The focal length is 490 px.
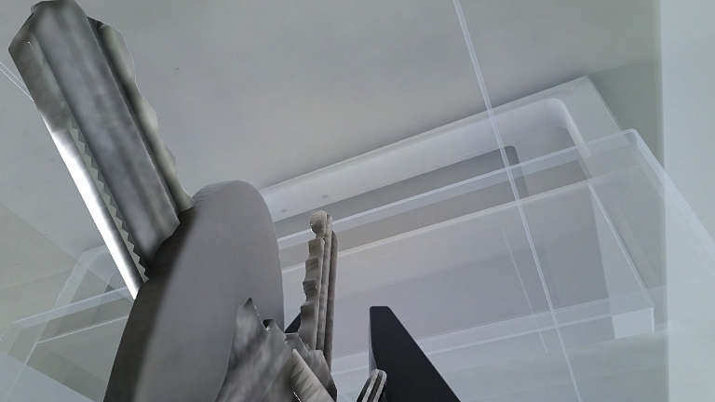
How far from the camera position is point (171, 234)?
1.43 inches

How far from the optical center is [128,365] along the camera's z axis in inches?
1.19

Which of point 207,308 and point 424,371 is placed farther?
point 424,371

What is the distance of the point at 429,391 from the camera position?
0.071 metres

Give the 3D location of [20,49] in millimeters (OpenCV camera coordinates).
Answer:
(-20, -9, 29)

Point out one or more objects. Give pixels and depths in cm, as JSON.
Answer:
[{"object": "keys", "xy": [191, 258], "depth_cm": 3.6}]

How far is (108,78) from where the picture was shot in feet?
0.110

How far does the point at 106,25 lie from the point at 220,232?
1.7 cm

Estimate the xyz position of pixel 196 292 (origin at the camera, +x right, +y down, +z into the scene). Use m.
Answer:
(-0.012, 0.007, 0.036)

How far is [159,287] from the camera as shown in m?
0.033

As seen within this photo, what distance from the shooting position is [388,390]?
7.1cm

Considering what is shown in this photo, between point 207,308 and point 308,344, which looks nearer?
point 207,308

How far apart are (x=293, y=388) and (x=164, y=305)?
0.019 metres

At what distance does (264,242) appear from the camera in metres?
0.049

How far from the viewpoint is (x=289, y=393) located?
0.046 meters
